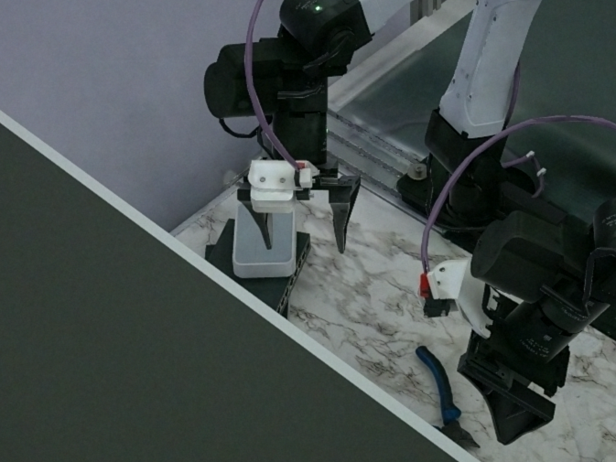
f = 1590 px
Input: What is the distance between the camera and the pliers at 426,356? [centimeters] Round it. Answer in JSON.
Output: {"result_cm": 177}
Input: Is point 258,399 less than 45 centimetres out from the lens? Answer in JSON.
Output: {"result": false}
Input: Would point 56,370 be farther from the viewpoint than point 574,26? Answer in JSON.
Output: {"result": false}
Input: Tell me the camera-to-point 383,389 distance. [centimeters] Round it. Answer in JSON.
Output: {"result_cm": 175}
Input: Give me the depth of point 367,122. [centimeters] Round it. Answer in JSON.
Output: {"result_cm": 207}
